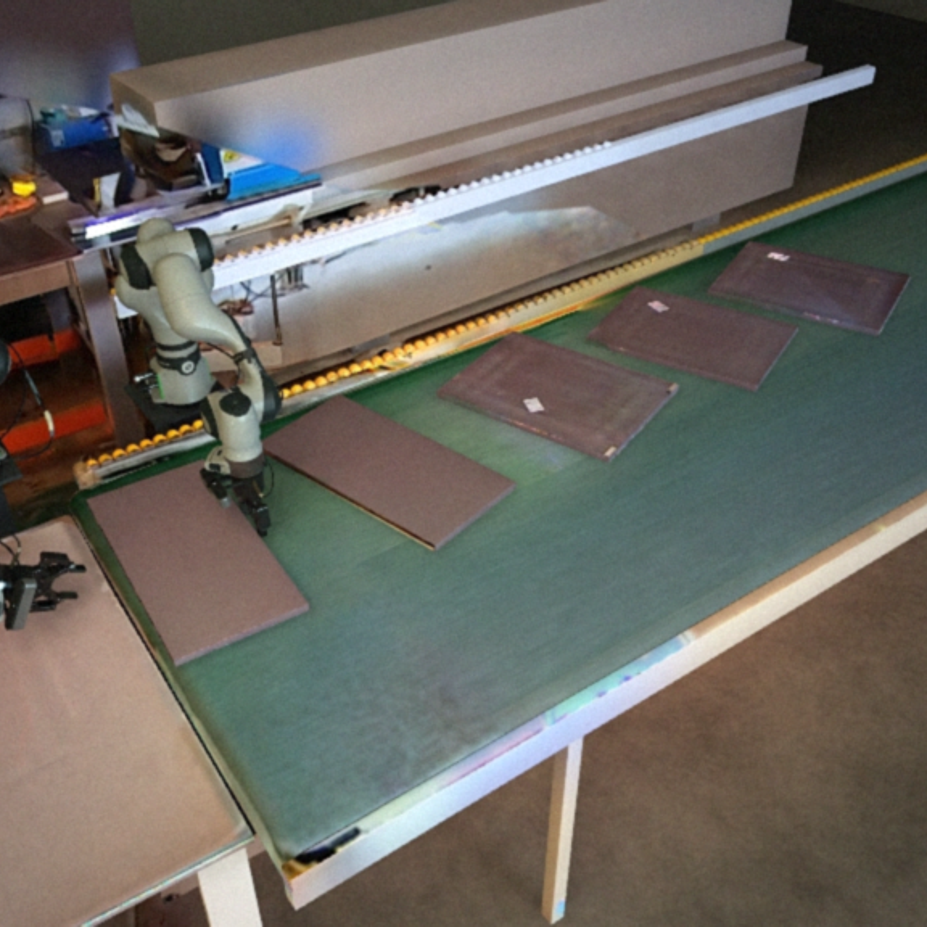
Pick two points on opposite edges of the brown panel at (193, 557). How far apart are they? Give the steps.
True span ~ 30.7 cm
Edge pixels: (133, 590), (251, 526)
Span in pixels = sqrt((251 - 133)**2 + (590 - 526)**2) = 134 px
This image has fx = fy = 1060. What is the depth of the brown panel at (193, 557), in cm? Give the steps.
Depth = focal length * true span / span in pixels = 1060 * 30.7 / 134 = 242.9 cm
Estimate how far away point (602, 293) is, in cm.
333.0
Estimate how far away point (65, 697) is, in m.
2.154
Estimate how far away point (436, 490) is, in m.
2.539
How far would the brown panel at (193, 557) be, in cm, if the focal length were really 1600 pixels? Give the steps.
Depth = focal length * true span / span in pixels = 1600 * 30.7 / 134 = 366.6 cm
